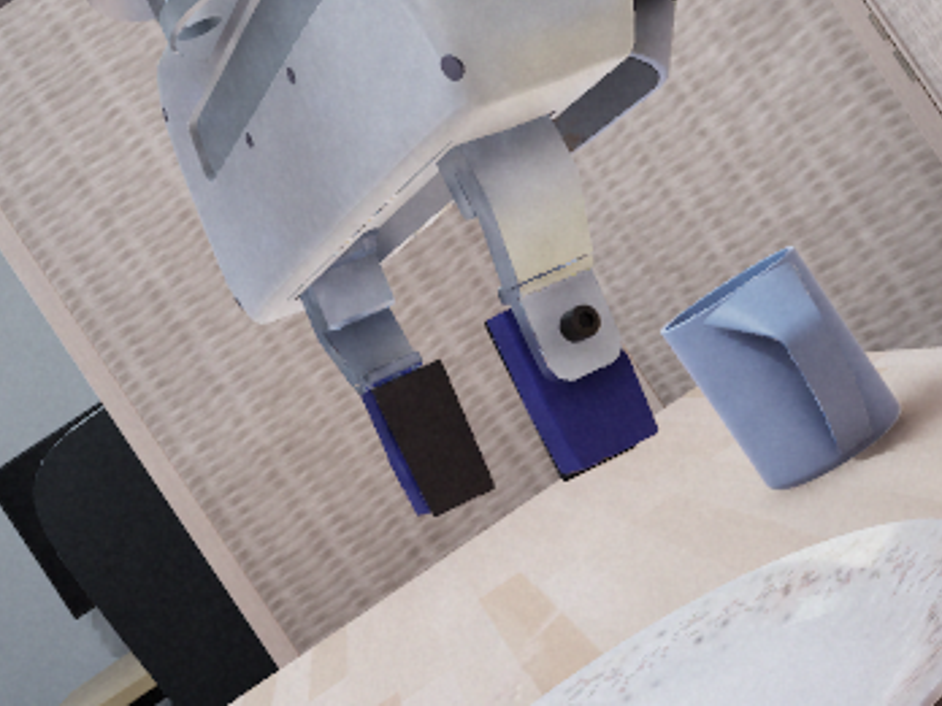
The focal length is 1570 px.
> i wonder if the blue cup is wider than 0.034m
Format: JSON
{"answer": true}
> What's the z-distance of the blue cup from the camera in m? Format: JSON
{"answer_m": 0.765}
